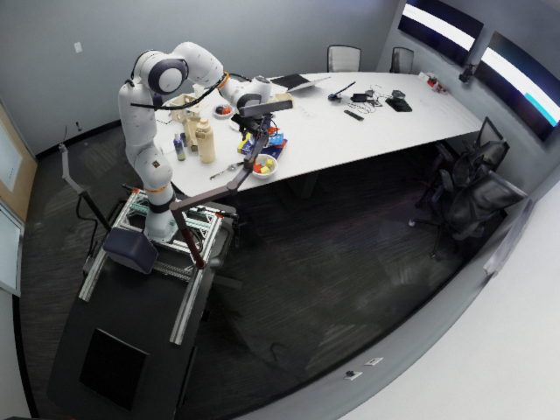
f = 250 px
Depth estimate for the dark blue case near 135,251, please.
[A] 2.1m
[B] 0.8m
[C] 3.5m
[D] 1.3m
[B] 0.8m
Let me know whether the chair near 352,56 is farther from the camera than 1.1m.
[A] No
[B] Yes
[B] Yes
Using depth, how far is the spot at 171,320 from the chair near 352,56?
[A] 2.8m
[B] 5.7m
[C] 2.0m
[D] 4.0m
[A] 2.8m
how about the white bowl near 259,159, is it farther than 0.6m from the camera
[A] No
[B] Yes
[B] Yes
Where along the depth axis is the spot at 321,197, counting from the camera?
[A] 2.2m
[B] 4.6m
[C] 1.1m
[A] 2.2m
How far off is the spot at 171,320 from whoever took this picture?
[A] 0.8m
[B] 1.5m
[A] 0.8m
